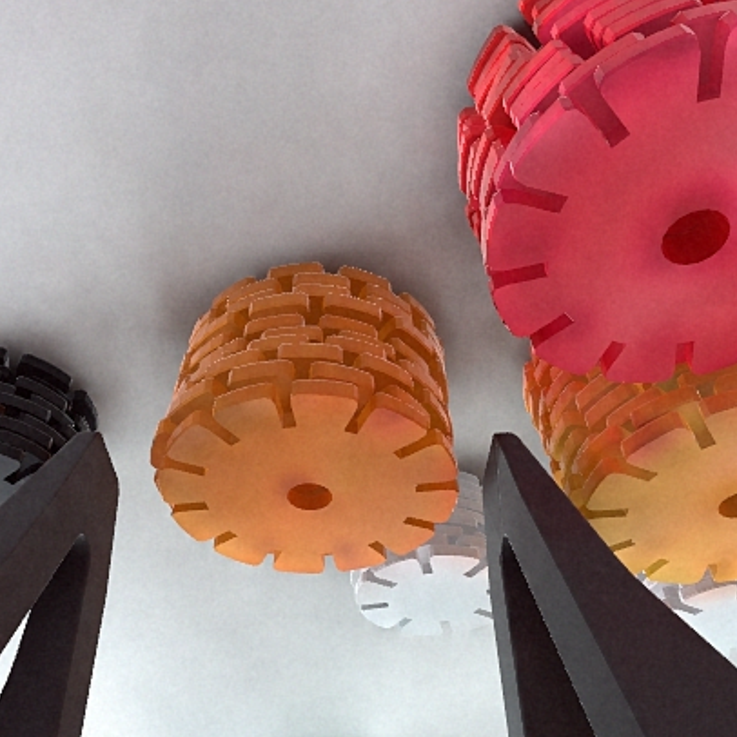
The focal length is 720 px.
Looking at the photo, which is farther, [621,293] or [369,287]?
[369,287]

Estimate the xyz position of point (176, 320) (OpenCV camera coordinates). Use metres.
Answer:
(-0.032, -0.008, 0.119)

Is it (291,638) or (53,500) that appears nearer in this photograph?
(53,500)

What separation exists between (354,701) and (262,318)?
0.174 meters

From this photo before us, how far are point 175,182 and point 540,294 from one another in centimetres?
5.4

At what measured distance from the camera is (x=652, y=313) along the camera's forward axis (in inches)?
3.26

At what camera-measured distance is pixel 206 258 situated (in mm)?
111

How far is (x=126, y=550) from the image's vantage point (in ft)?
0.548

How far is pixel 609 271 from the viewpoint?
7.9cm

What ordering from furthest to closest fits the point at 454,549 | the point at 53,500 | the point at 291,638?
the point at 291,638
the point at 454,549
the point at 53,500

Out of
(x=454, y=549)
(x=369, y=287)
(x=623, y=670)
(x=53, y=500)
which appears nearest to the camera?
(x=623, y=670)

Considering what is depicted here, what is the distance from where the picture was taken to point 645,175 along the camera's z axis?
7.1cm

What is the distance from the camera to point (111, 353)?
124 millimetres

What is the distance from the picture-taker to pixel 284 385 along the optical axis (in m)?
0.094

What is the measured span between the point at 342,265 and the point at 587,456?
0.046 m

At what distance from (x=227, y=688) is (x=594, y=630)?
0.608ft

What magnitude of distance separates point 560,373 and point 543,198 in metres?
0.044

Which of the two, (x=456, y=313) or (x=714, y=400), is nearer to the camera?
(x=714, y=400)

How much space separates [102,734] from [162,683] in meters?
0.053

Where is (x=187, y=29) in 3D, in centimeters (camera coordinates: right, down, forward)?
(-2.2, -4.1, 8.8)

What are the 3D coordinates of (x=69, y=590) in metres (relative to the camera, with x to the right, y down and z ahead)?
(-0.042, 0.031, 0.098)

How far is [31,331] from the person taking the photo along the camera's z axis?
0.120m

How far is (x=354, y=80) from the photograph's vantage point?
9.3 cm
